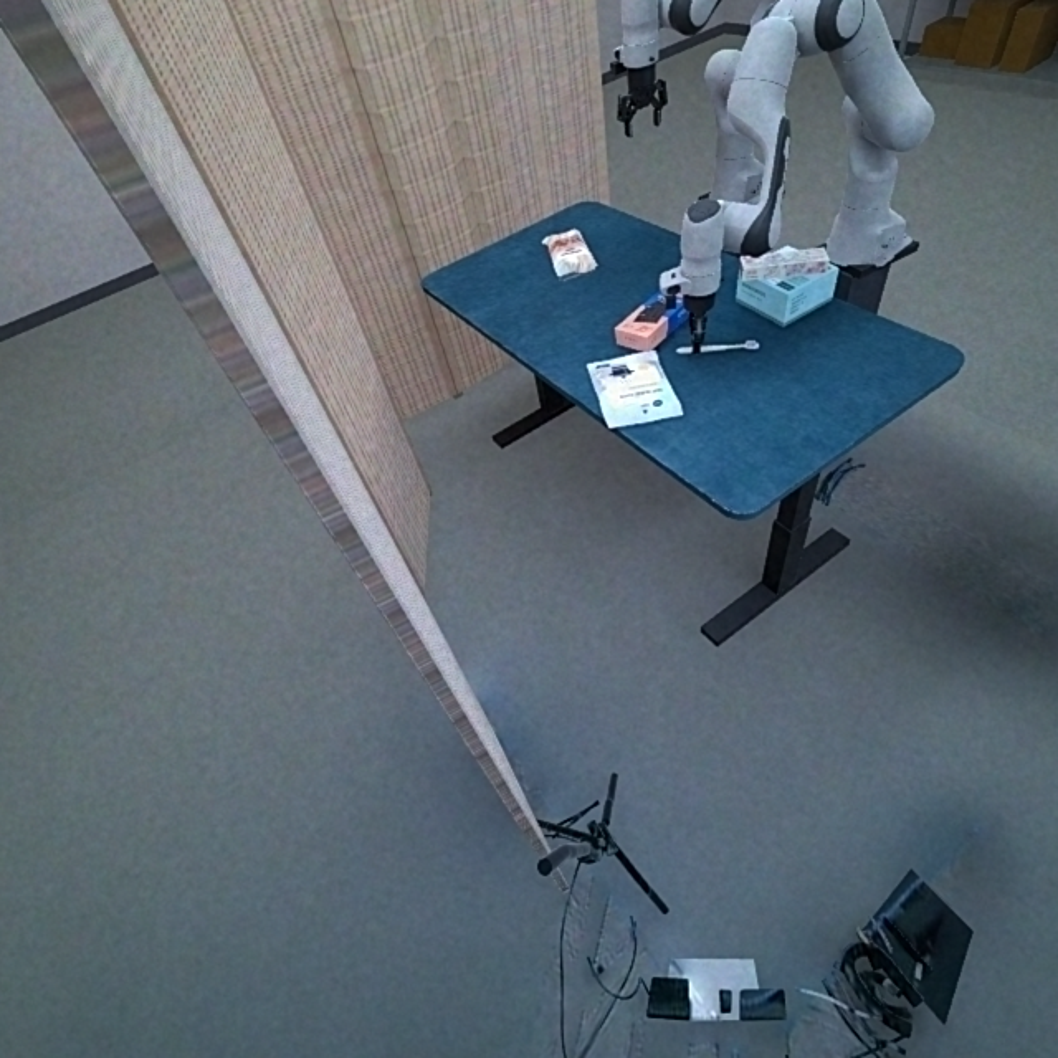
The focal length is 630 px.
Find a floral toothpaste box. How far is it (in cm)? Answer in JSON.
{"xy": [810, 258], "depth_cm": 152.5}
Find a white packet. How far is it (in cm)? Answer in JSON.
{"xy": [620, 389], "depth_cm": 149.6}
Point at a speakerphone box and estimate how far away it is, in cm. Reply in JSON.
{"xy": [812, 288], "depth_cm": 153.3}
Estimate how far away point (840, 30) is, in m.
1.19
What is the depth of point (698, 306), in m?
1.43
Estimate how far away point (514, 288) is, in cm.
191.2
